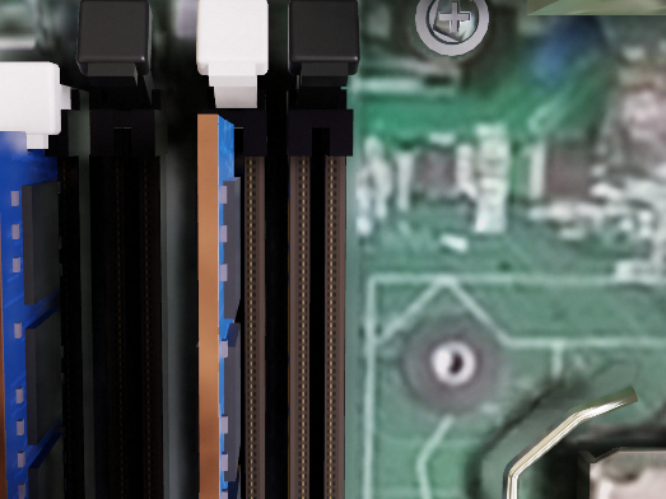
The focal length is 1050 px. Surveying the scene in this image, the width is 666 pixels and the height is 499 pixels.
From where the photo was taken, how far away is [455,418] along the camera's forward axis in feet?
0.409

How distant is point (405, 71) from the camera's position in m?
0.120

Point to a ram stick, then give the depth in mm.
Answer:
[218, 353], 76 mm

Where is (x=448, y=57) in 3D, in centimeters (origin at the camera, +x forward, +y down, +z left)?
(12.0, -2.2, -1.3)

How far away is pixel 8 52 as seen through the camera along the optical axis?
117 millimetres

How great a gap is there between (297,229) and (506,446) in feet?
0.121

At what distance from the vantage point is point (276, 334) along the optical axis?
12.2cm

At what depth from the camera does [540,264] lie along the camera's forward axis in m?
0.123

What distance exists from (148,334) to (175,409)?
13 millimetres

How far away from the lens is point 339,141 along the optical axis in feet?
0.350

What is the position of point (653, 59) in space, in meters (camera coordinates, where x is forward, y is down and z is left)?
(0.121, -0.022, -0.037)

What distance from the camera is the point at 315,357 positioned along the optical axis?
12.2 centimetres

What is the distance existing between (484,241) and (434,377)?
1.7 cm

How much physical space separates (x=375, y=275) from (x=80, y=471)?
40 millimetres

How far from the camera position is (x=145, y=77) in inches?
4.21
